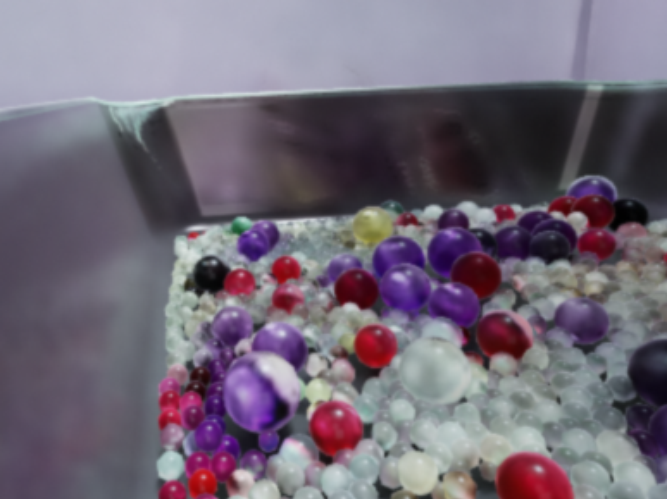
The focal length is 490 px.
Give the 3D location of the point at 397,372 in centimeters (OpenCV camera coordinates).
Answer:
(1.0, 2.1, 8.6)

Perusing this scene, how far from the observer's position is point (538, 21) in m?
0.365

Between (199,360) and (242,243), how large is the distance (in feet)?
0.179

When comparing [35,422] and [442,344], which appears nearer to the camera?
[35,422]

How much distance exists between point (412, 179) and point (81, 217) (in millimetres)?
136

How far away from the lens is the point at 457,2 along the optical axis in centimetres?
35.6

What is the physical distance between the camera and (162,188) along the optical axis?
0.164m

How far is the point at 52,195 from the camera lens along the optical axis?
2.79 inches

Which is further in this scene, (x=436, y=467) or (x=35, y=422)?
(x=436, y=467)

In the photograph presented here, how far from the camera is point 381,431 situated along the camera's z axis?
0.072m

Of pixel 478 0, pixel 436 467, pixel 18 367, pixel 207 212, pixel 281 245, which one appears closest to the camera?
pixel 18 367

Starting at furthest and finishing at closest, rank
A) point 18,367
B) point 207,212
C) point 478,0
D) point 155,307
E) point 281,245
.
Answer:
point 478,0
point 207,212
point 281,245
point 155,307
point 18,367

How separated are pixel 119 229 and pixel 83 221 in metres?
0.028

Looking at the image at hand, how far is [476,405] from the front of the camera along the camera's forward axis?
8.1 centimetres

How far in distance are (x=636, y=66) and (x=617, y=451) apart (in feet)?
1.020

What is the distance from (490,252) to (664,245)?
0.051 m

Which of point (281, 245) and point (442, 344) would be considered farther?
point (281, 245)

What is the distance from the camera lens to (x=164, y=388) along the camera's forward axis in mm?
79

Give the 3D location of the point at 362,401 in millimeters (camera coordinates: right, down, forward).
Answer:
(4, 23, 78)

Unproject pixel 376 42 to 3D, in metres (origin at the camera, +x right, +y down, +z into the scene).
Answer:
(0.029, -0.149, 0.359)

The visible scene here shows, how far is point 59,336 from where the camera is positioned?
5.7 cm

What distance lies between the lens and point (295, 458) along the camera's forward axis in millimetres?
65

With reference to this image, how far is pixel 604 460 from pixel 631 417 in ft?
0.045
